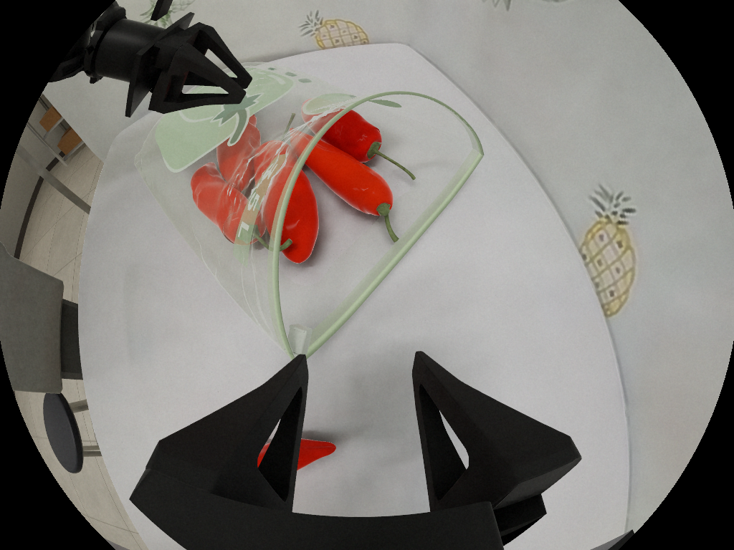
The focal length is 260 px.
Judging by depth only, is the red pepper at pixel <328, 157> nearer to the viewer than the clear bag at pixel <246, 194>? True or false? False.
Tell me which of the point at <188, 305> and the point at <558, 262> sits nearer to the lens. The point at <188, 305>.
From the camera, how far is the point at <159, 362> in metres? 0.170 meters.
